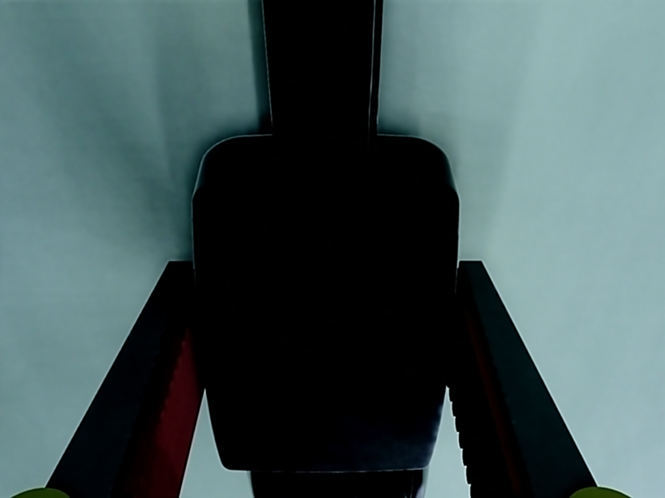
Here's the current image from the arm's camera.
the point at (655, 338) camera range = 18 cm
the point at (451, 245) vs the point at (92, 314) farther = The point at (92, 314)
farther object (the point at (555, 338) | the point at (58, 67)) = The point at (555, 338)
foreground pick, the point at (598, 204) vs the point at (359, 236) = The point at (359, 236)
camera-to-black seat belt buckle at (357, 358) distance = 12 cm
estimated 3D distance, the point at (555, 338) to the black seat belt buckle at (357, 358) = 8 cm
